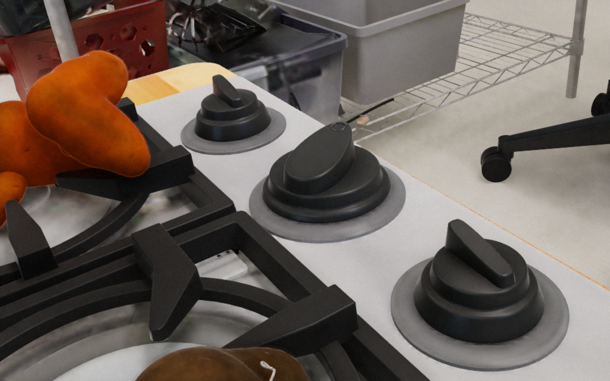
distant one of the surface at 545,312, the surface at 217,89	the surface at 217,89
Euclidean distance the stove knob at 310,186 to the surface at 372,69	1145 mm
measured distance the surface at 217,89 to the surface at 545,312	180 mm
